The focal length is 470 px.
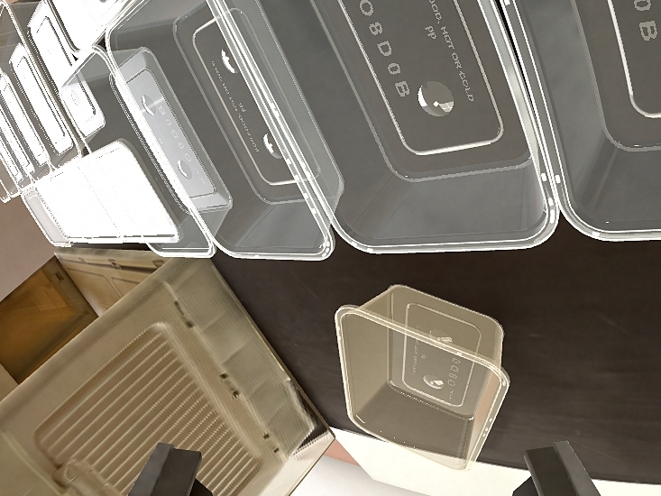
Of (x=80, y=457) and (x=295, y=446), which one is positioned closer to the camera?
(x=80, y=457)

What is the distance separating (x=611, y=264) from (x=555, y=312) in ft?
0.17

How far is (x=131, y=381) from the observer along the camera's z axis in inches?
14.91

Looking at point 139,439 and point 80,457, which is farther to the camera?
point 139,439

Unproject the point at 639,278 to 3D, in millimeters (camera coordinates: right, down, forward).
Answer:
(154, 18, 199)

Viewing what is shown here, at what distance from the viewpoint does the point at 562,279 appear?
228 mm

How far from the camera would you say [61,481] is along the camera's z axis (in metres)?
0.32

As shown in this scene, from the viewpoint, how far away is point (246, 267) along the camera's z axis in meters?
0.41

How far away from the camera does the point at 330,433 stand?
541 millimetres

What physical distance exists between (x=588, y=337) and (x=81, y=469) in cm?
40.2

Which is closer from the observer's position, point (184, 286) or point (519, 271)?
point (519, 271)

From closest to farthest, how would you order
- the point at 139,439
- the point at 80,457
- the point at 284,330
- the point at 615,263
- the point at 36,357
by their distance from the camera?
the point at 615,263, the point at 80,457, the point at 139,439, the point at 284,330, the point at 36,357

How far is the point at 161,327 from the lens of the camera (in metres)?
0.40

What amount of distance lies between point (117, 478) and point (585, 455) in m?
0.40

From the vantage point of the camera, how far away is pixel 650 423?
0.834 feet

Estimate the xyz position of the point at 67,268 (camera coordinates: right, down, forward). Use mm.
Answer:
(-497, 45, 794)

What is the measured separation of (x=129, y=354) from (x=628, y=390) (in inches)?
15.21

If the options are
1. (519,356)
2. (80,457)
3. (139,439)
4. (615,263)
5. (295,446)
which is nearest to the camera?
(615,263)

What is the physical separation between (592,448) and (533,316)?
6.02 inches

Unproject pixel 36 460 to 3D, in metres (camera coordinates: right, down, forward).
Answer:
(-0.244, 0.179, 0.312)

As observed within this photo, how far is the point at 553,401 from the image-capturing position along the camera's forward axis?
0.29 meters

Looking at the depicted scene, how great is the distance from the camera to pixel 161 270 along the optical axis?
0.41 meters

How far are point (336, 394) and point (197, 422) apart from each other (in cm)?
14.7
